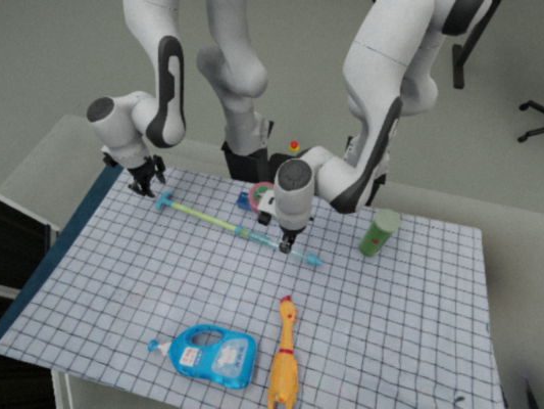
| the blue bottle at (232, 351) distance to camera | 754 millimeters |
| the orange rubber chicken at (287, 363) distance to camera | 743 millimeters |
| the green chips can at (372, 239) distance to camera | 831 millimeters |
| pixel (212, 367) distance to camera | 738 millimeters |
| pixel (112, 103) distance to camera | 677 millimeters |
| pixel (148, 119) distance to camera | 701 millimeters |
